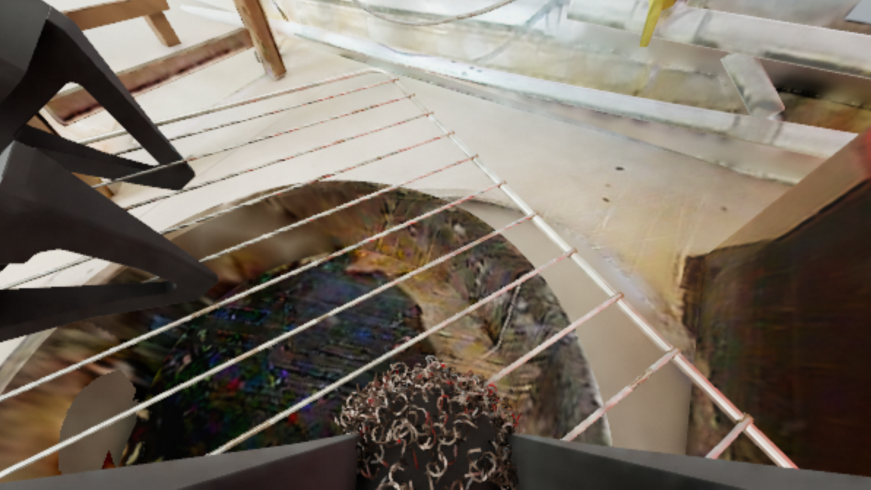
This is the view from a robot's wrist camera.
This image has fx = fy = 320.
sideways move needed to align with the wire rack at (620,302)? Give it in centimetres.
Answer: 7.2 to the right
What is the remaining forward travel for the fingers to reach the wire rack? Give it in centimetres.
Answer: 3.5
